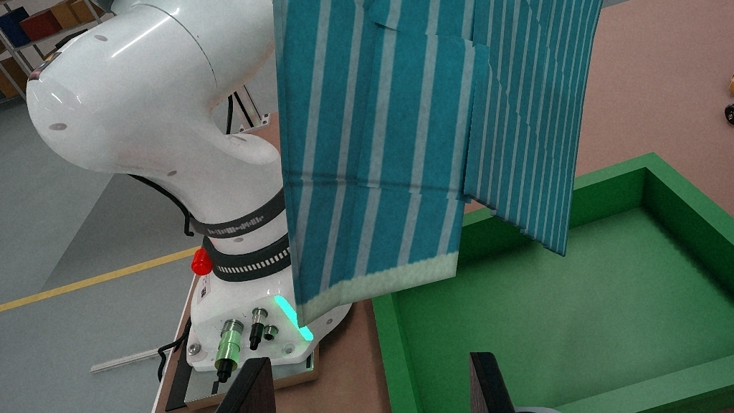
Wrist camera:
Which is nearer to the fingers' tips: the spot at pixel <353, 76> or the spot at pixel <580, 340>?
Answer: spot at pixel <353, 76>
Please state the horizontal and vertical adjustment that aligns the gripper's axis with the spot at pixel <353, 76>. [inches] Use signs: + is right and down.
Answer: [-1, -4]
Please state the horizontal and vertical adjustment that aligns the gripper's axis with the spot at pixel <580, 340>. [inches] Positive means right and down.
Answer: [7, 5]
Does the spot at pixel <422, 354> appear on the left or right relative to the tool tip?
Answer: right
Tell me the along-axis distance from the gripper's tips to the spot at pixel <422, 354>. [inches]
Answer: 15
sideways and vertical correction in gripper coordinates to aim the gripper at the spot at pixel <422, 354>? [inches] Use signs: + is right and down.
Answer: [1, 6]
